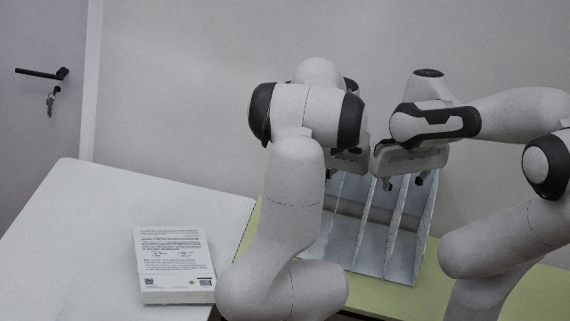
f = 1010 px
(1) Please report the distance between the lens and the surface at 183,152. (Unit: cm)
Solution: 287 cm
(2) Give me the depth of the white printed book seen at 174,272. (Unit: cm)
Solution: 246 cm
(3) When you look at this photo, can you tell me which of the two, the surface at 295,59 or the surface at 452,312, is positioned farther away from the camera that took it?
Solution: The surface at 295,59
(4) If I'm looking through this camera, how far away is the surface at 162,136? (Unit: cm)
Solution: 286 cm
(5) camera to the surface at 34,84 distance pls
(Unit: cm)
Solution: 297 cm
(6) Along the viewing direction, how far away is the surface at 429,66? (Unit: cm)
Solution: 261 cm
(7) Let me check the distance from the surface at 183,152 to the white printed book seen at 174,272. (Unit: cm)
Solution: 51 cm
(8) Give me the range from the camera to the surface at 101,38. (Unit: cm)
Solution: 275 cm
